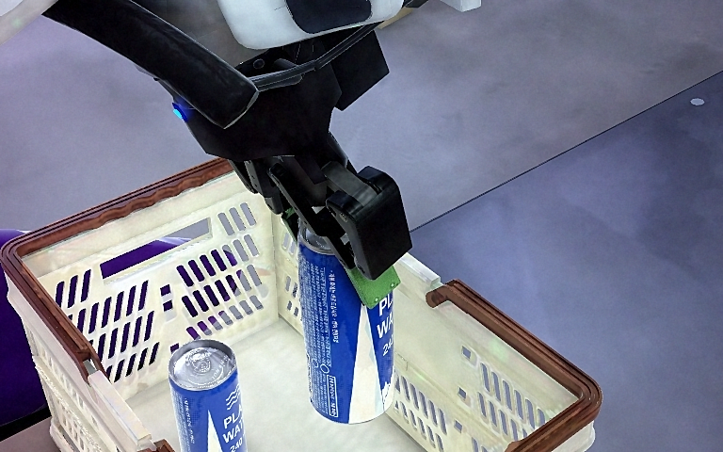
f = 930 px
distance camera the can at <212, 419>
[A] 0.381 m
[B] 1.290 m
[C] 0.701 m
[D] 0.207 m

C

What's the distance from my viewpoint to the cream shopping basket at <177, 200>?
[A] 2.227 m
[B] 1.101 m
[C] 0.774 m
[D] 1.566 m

C

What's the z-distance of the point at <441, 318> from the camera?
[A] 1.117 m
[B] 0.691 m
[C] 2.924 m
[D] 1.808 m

B

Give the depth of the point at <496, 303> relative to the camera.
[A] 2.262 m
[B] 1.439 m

A

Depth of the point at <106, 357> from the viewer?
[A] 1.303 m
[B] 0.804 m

B

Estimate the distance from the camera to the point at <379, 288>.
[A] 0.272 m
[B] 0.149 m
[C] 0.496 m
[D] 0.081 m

C

